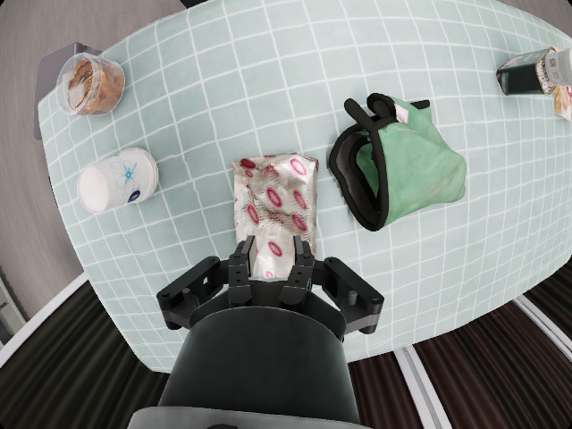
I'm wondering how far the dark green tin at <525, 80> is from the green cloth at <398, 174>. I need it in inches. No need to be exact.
11 in.
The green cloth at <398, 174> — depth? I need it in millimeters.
215 mm.
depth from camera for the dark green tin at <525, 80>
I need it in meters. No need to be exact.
0.18 m.
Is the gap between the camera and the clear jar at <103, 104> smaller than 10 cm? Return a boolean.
False
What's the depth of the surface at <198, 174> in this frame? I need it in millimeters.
292 mm.
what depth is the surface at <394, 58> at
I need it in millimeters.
240 mm.
